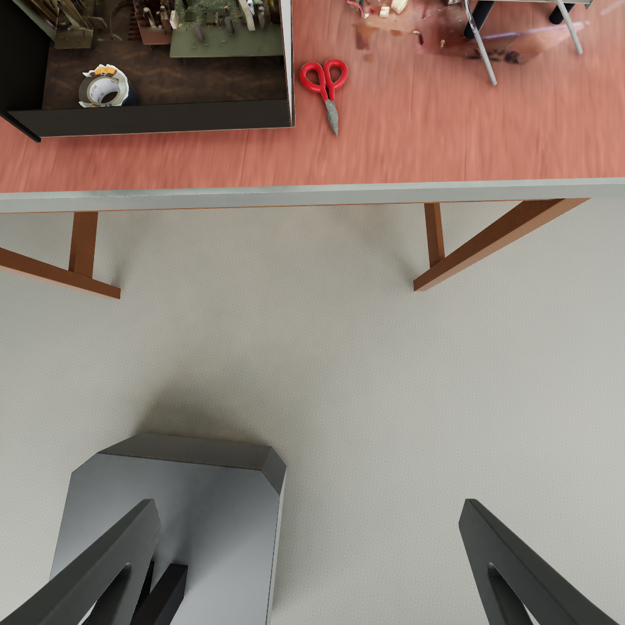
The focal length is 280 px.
Distance to the spot at pixel (x=403, y=503) exceeds distance to the red handled small scissors at (x=340, y=63) by how much? Reply in plain English.
Answer:
The depth offset of the spot at pixel (x=403, y=503) relative to the red handled small scissors at (x=340, y=63) is 24.9 inches.
What's the z-distance of the spot at pixel (x=132, y=401) from the camera? Reply in plain English.
Answer:
The distance from the camera to the spot at pixel (x=132, y=401) is 41.9 inches.
Estimate depth: the spot at pixel (x=498, y=132). Reply in plain English.
Answer:
The distance from the camera to the spot at pixel (x=498, y=132) is 14.6 inches.
Compute the norm of the vector from the red handled small scissors at (x=340, y=63) to the spot at pixel (x=2, y=61). Reply in plain English.
Answer:
From the red handled small scissors at (x=340, y=63) to the spot at pixel (x=2, y=61) it is 15.4 inches.
what's the real distance the spot at pixel (x=189, y=92) to the spot at pixel (x=44, y=439)
Reply in plain English.
Answer:
The estimated distance from the spot at pixel (x=44, y=439) to the spot at pixel (x=189, y=92) is 52.2 inches.
If I'm looking through this camera, how far away is the spot at pixel (x=2, y=61)? Reply in plain English.
Answer:
Looking through the camera, the spot at pixel (x=2, y=61) is about 12.2 inches away.
Need depth of the spot at pixel (x=472, y=110) from the camera. Reply in plain English.
Answer:
The z-distance from the camera to the spot at pixel (x=472, y=110) is 14.8 inches.
Quick one: depth of the spot at pixel (x=44, y=439)? Reply in plain English.
Answer:
The depth of the spot at pixel (x=44, y=439) is 41.1 inches.
